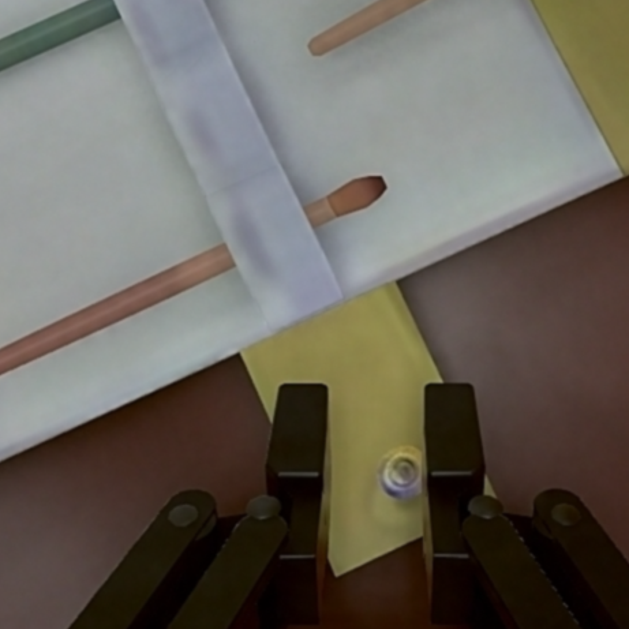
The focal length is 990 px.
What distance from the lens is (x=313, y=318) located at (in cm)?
18.0

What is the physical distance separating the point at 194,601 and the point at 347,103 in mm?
100

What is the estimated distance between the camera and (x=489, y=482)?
0.173 meters

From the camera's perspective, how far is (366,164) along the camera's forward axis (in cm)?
18.2

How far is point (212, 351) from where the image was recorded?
0.180 m

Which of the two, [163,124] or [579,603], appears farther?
[163,124]

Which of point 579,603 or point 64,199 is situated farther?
point 64,199

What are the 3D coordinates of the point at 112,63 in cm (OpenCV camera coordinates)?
(-3.8, -4.8, 18.8)

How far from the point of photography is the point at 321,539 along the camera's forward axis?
13.2 centimetres

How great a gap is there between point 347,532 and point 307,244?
0.051 m

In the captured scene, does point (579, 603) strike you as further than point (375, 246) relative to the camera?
No

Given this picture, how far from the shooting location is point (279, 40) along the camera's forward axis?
18.6cm

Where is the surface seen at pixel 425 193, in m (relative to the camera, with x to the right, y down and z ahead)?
(0.020, -0.023, 0.181)

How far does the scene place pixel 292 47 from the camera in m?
0.186

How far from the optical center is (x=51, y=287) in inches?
7.25

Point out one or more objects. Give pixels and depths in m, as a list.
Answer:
- green brush (26,47): 0.185 m
- pink brush (194,265): 0.180 m

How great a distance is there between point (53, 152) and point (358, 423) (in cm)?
7.6
